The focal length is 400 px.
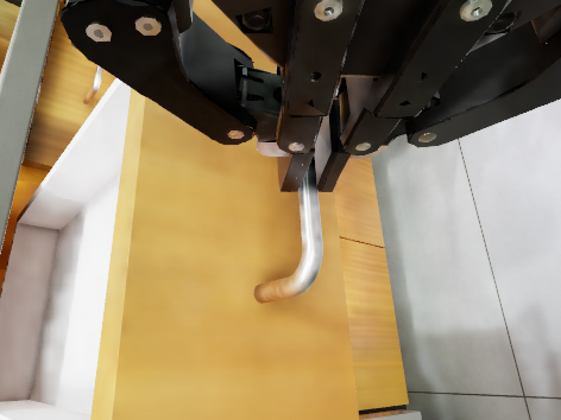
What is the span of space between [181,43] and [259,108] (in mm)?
32

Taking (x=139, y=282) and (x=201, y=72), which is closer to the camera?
(x=201, y=72)

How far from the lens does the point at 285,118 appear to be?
0.11 m

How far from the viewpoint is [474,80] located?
110 millimetres

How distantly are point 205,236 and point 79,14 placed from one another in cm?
10.1

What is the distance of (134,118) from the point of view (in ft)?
0.54

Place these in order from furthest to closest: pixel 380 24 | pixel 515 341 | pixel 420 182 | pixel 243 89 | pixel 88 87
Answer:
1. pixel 420 182
2. pixel 515 341
3. pixel 88 87
4. pixel 243 89
5. pixel 380 24

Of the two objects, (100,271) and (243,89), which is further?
(100,271)

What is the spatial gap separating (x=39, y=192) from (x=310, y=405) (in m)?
0.41

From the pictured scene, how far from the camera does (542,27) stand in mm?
91

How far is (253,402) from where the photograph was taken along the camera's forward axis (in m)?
0.15

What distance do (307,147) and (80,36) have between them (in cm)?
6.9

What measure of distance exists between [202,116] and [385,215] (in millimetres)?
983

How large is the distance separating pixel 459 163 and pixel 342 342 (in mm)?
836

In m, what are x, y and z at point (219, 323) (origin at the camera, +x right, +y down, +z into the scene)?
(-0.023, 0.042, 0.153)

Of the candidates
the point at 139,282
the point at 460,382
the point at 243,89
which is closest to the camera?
the point at 243,89

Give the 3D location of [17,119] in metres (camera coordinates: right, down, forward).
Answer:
(-0.300, -0.104, 0.435)

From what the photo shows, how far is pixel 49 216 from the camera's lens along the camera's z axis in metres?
0.52

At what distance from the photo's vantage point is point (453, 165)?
36.89 inches

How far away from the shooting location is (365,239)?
861mm

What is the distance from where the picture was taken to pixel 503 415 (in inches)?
30.70

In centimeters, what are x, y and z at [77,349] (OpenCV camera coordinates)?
(-20.3, 13.9, 39.8)

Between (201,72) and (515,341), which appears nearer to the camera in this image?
(201,72)
